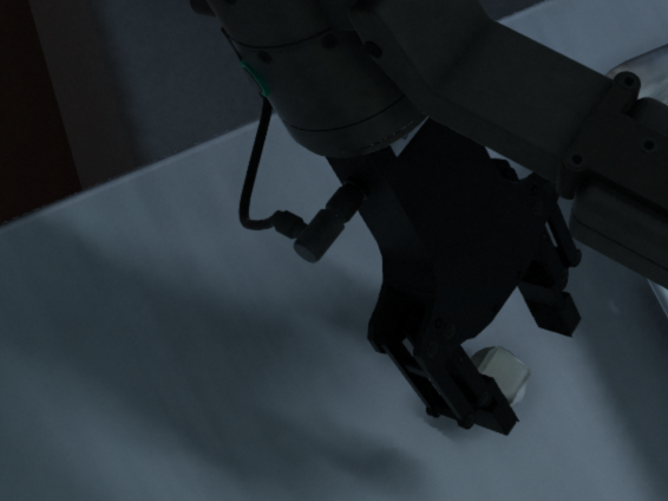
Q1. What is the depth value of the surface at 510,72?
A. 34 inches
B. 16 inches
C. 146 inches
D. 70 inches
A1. B. 16 inches

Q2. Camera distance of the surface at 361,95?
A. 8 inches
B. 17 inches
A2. B. 17 inches

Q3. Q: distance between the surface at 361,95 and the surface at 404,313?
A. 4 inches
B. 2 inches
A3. A. 4 inches

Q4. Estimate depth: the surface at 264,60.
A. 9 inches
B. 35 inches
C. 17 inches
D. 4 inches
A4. C. 17 inches

